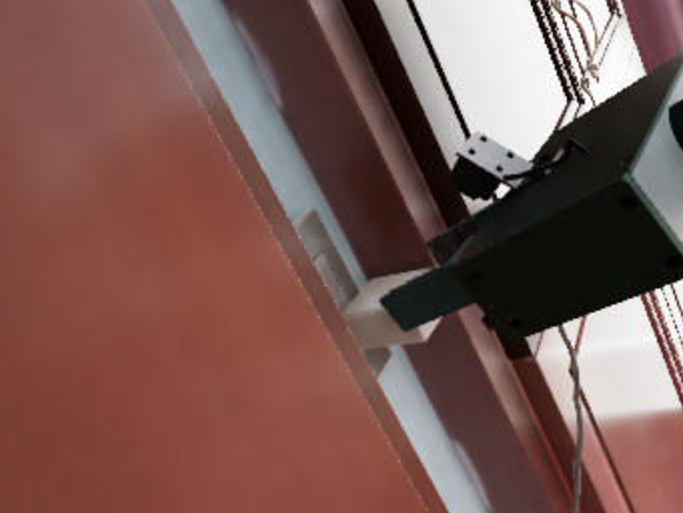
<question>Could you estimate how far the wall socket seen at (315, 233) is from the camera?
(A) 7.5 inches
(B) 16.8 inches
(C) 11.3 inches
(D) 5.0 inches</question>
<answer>(B)</answer>
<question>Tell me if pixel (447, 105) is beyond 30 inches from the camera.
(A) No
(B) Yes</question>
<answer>(A)</answer>
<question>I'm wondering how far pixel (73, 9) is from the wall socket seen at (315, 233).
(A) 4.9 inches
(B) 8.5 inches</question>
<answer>(B)</answer>
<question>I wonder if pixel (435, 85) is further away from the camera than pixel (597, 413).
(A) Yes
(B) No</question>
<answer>(B)</answer>
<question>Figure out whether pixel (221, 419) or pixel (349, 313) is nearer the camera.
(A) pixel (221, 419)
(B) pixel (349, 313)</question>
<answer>(A)</answer>
